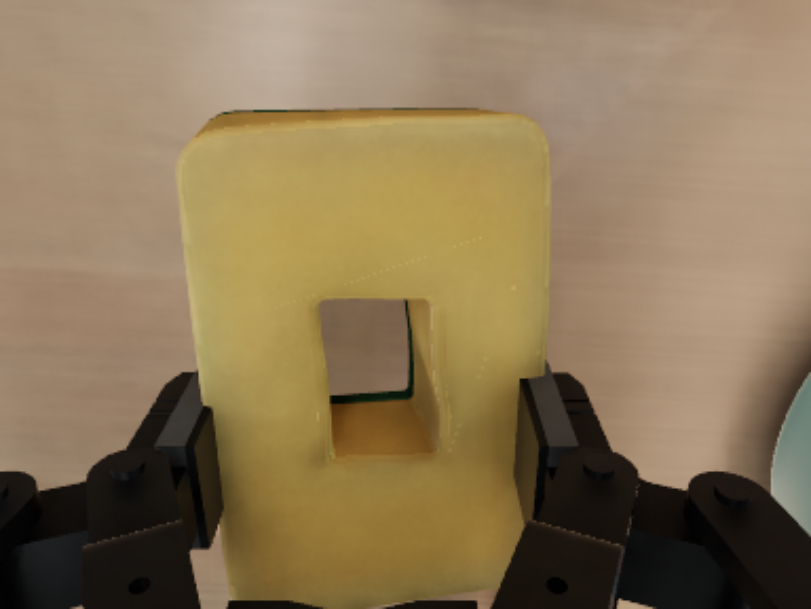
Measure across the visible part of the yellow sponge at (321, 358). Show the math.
Physical span ~ 6.4 cm
Endpoints: (196, 358), (547, 358)
Span in the image = 547 - 196 = 351 px
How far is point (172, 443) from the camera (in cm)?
11.7
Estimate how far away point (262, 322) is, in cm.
12.2
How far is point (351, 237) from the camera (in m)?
0.119
